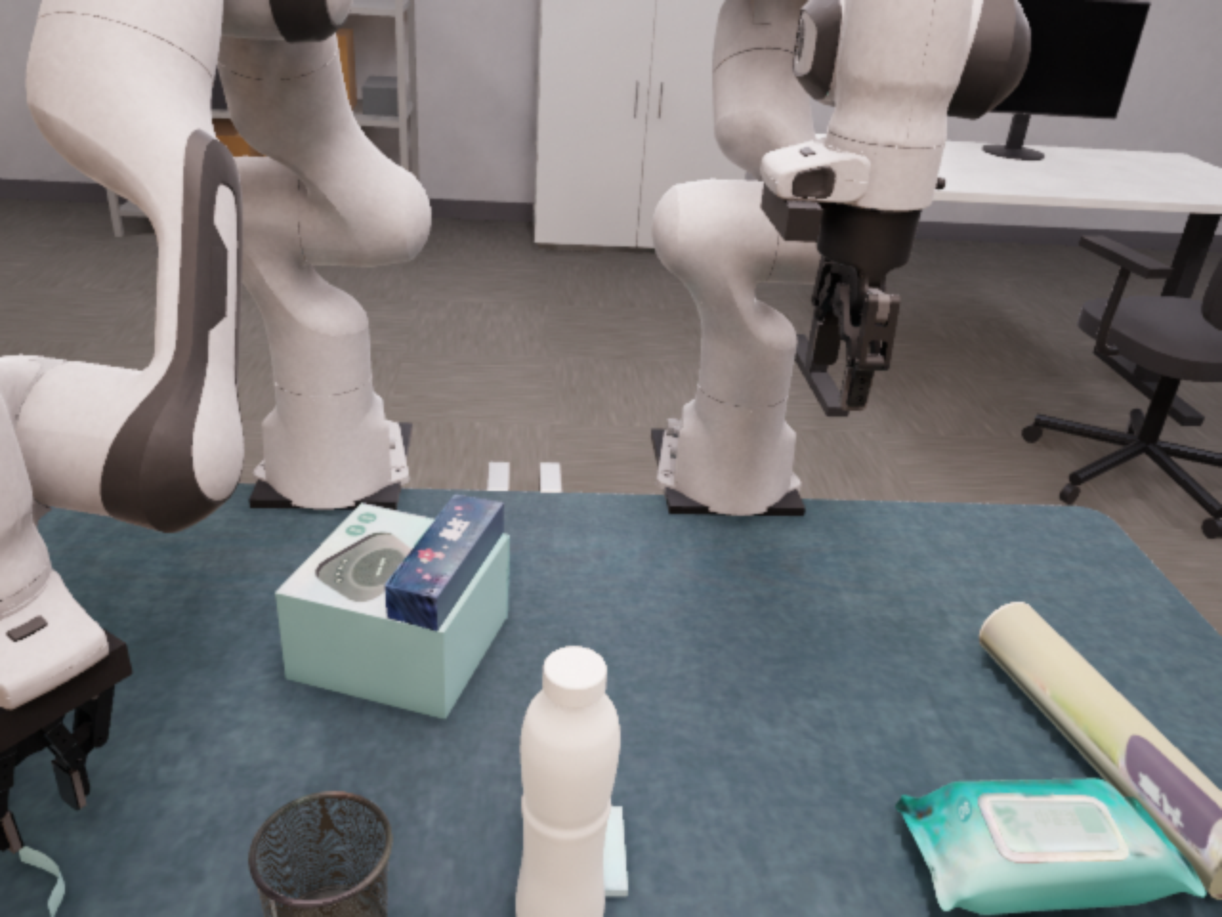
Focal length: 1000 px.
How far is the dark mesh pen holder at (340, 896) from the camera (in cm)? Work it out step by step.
Physical size ≈ 9.2 cm
Opposite edges: (248, 853), (391, 853)
Size in pixels = 391 - 248 = 143 px
Distance from the camera = focal length × physical size / size in pixels = 1000 × 9.2 / 143 = 64.3 cm
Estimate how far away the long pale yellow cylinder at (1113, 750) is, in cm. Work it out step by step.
Physical size ≈ 6.2 cm
Opposite edges: (1094, 769), (1147, 720)
Size in pixels = √((1147 - 1094)² + (769 - 720)²) = 72 px
Distance from the camera = focal length × physical size / size in pixels = 1000 × 6.2 / 72 = 86.1 cm
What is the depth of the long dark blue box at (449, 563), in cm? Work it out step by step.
Physical size ≈ 6.0 cm
Opposite edges: (418, 542), (472, 578)
Size in pixels = √((472 - 418)² + (578 - 542)²) = 65 px
Distance from the camera = focal length × physical size / size in pixels = 1000 × 6.0 / 65 = 92.3 cm
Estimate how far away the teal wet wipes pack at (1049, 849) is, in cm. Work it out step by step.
Physical size ≈ 10.0 cm
Opposite edges: (1045, 779), (1054, 909)
Size in pixels = √((1054 - 1045)² + (909 - 779)²) = 130 px
Distance from the camera = focal length × physical size / size in pixels = 1000 × 10.0 / 130 = 76.9 cm
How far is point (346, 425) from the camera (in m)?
1.16
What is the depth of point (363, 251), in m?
1.05
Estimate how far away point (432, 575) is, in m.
0.86
